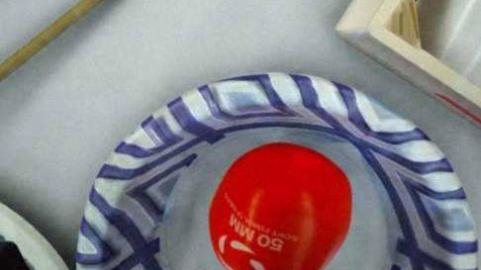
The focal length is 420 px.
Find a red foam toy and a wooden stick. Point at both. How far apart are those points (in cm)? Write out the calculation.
Red foam toy: pixel (269, 223), depth ≈ 14.5 cm
Wooden stick: pixel (20, 57), depth ≈ 16.6 cm
Offset in the image plane ≈ 11.4 cm
Depth offset = 16.6 - 14.5 = 2.1 cm
Total distance = sqrt(offset in the image plane^2 + depth offset^2) = sqrt(11.4^2 + 2.1^2) = 11.6 cm
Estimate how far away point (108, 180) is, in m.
0.15
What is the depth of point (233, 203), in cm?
15.2
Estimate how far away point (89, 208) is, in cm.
15.2
